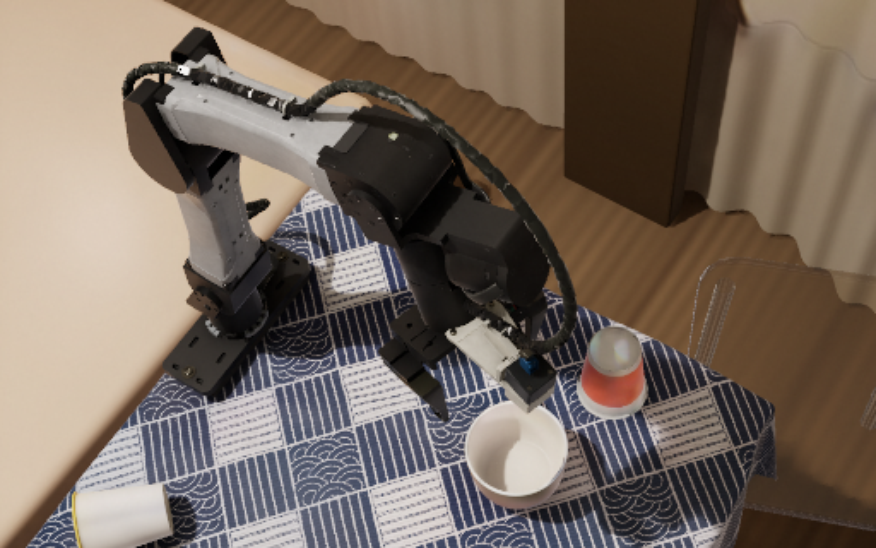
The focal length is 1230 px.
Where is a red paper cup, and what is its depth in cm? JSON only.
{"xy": [606, 370], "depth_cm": 126.0}
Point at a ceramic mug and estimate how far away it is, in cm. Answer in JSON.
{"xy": [503, 447], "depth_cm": 131.7}
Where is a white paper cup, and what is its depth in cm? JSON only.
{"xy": [108, 516], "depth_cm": 125.0}
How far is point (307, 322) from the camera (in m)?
1.43
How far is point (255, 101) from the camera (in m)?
0.94
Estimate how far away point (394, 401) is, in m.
1.36
